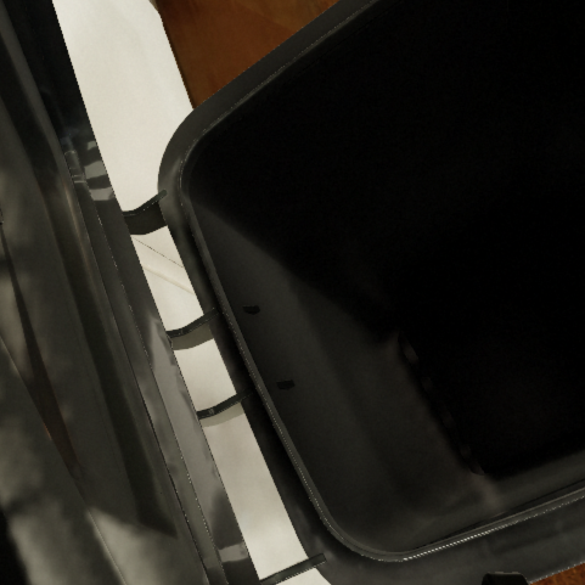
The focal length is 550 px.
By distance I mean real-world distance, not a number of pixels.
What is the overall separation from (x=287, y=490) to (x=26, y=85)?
0.332 m

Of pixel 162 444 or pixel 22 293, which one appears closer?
pixel 22 293

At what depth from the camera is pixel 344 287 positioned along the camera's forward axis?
94.6 centimetres

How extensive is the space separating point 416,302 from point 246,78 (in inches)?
30.28

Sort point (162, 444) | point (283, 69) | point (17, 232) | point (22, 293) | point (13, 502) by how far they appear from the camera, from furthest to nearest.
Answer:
point (283, 69), point (162, 444), point (17, 232), point (22, 293), point (13, 502)

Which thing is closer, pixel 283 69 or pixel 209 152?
pixel 283 69

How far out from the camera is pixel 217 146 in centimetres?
53.9

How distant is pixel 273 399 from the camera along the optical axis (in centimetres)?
44.1

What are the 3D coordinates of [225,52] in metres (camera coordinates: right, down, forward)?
(-0.228, -0.793, 1.886)

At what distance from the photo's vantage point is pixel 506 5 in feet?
1.820

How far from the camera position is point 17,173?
293mm

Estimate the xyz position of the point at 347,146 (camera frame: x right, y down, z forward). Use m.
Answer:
(0.059, -0.160, 0.631)

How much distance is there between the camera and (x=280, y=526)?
3.402 ft

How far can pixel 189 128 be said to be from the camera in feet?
1.777

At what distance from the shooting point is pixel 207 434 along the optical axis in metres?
0.933

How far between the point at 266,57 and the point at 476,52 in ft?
0.723

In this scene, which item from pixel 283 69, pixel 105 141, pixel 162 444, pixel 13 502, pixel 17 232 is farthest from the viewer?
pixel 105 141

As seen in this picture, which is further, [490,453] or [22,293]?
[490,453]

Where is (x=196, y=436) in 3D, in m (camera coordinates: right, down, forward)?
(-0.069, 0.102, 0.380)

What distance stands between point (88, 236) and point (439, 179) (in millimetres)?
526

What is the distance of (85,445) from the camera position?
200 mm

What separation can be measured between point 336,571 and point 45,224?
0.306m

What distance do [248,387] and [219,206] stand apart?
22.1cm
